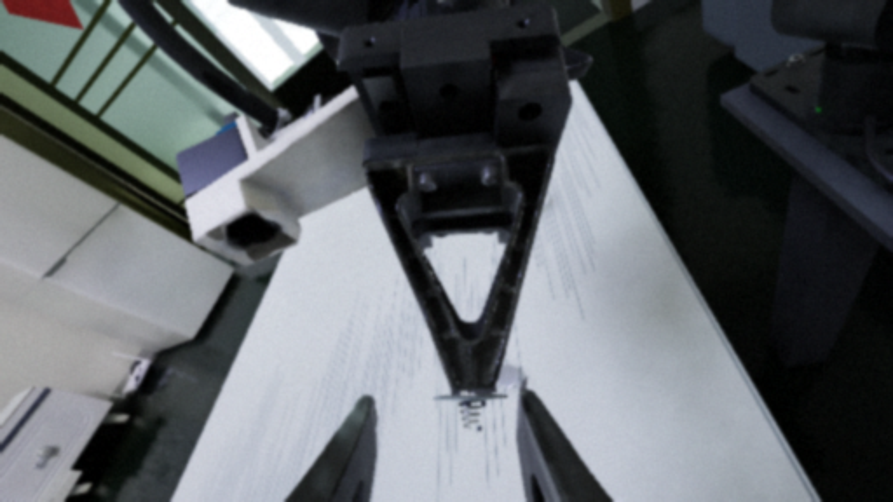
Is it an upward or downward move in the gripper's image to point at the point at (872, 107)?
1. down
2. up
2. up
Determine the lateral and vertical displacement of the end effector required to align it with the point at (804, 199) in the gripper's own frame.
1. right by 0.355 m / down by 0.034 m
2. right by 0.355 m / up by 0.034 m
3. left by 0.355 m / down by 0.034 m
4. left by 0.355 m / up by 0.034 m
1. right by 0.355 m / down by 0.034 m
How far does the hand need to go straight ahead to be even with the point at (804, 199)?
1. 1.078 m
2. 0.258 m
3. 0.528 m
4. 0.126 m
2. 0.258 m
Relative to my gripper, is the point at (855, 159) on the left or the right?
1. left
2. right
2. right
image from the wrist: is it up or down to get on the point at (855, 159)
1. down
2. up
2. up
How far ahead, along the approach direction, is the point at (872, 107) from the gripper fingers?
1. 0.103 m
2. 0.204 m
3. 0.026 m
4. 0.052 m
2. 0.204 m
